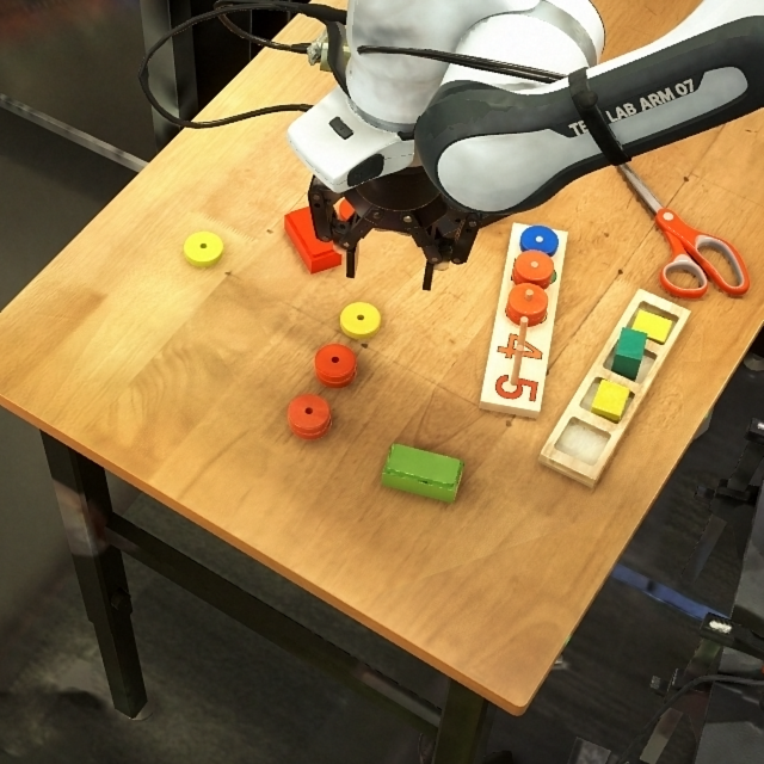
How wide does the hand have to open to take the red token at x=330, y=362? Looks like 0.04 m.
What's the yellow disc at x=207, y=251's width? It measures about 0.04 m.
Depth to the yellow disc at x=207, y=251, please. It's roughly 1.42 m from the lens.
